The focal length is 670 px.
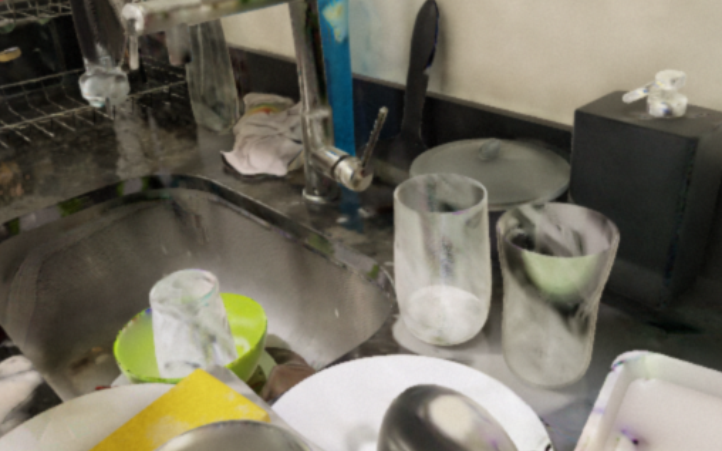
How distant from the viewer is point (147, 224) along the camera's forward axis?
875mm

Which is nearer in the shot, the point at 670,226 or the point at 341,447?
the point at 341,447

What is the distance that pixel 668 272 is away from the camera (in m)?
0.520

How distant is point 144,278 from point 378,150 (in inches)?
14.18

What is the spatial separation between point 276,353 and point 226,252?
17.6cm

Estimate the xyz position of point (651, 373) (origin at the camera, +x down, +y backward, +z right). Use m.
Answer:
(0.094, -0.428, 0.185)

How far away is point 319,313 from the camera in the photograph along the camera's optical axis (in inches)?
29.64

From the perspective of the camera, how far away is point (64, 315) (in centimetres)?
82.9

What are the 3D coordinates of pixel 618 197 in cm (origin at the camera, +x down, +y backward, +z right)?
(-2.2, -52.7, 20.3)

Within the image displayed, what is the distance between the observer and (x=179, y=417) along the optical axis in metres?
0.415

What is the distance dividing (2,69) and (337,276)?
0.741 meters

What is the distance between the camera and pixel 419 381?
47.0cm

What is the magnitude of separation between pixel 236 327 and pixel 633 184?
1.487ft

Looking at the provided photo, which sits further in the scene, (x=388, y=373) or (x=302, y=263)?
(x=302, y=263)

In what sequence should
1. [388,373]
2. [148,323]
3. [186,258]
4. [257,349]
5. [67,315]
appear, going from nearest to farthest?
[388,373] < [257,349] < [148,323] < [67,315] < [186,258]

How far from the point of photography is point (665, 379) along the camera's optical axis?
42.5 cm

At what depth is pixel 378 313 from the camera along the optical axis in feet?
2.195
